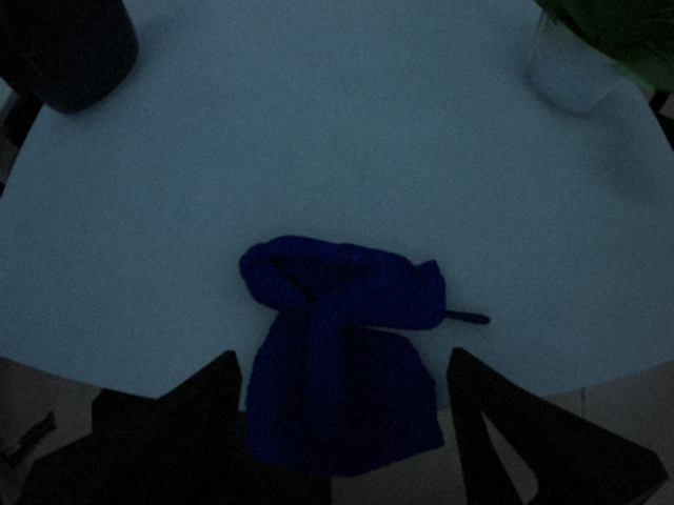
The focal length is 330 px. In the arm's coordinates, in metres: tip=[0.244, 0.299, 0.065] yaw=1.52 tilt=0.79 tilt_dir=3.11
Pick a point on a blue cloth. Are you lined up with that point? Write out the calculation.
Blue cloth: at (322, 392)
Where the gripper would land if lowered vertically: (345, 365)
Gap right in the picture ≈ -0.010 m
Gap up in the picture ≈ -0.014 m
Picture right, in the arm's axes = (cos(yaw), sin(yaw)) = (cos(1.52), sin(1.52)) = (0.051, 0.999)
Picture up, in the arm's axes = (-sin(yaw), cos(yaw)) = (-0.999, 0.051)
Move = gap right × picture right + gap up × picture up = -0.010 × (0.051, 0.999) + (-0.014) × (-0.999, 0.051) = (0.013, -0.011) m
Goal = tip + move = (0.244, 0.299) + (0.013, -0.011) = (0.257, 0.288) m
Distance to move = √(0.013² + (-0.011)²) = 0.017 m
Lined up (within 0.02 m)? 0.017 < 0.02, so yes
